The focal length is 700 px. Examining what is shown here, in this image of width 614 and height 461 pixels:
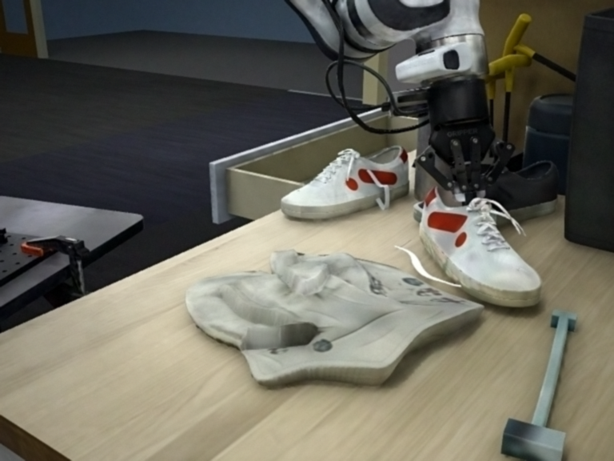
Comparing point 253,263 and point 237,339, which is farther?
point 253,263

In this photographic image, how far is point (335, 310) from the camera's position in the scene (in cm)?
70.9

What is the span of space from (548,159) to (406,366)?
0.596 metres

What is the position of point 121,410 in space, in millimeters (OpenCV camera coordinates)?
(-162, 157, 608)

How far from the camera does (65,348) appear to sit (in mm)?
705

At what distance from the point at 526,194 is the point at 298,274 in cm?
42.9

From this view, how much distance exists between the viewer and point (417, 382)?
645 mm

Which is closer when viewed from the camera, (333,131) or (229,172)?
(229,172)

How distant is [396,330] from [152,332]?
259 millimetres

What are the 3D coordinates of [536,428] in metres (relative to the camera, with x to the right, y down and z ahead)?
(0.181, 0.156, 0.549)

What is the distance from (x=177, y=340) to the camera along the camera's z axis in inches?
28.30

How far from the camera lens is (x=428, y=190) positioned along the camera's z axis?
3.594ft

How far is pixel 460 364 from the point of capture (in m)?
0.673

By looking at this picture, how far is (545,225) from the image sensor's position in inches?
40.05

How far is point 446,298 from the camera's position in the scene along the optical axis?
0.770 meters

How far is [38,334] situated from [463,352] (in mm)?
440

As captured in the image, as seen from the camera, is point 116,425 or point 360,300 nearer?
point 116,425
